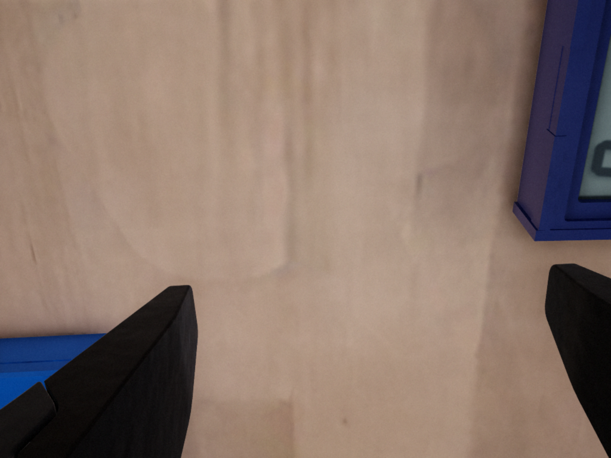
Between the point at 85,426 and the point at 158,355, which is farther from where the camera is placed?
the point at 158,355

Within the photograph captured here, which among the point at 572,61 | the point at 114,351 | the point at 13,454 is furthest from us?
the point at 572,61

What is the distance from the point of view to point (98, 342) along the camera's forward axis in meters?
0.09

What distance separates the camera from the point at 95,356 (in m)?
0.08

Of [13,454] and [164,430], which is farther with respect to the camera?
[164,430]

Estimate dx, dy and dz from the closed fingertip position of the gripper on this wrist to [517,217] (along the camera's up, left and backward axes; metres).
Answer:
(0.015, -0.035, -0.029)

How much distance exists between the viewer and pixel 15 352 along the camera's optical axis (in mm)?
151

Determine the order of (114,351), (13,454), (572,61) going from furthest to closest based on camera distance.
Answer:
(572,61)
(114,351)
(13,454)

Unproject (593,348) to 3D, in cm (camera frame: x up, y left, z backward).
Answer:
(-1.7, -4.2, -9.4)

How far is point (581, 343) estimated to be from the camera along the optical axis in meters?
0.10

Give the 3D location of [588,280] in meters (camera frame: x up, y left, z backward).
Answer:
(-0.008, -0.043, -0.099)

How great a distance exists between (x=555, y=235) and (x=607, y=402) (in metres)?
0.05

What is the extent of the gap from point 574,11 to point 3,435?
0.11 m

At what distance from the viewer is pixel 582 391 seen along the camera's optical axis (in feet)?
0.32

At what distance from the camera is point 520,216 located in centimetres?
13.9

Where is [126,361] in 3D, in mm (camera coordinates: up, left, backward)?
(-16, 22, -80)

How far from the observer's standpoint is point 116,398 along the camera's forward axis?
0.07 metres

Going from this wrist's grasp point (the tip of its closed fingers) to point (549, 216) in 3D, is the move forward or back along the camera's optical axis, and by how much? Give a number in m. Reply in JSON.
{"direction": "forward", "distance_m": 0.018}

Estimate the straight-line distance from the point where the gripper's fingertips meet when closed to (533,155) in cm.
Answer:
5.0

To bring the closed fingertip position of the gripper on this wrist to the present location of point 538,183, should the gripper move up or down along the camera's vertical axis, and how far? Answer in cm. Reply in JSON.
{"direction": "up", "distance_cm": 2.2}

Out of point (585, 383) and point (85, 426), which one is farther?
point (585, 383)

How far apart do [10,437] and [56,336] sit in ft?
0.32

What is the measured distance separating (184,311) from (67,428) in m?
0.04

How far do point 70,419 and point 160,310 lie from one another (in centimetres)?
3.0

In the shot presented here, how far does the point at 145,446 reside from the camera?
0.08 meters

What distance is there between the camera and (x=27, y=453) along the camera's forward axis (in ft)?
0.20
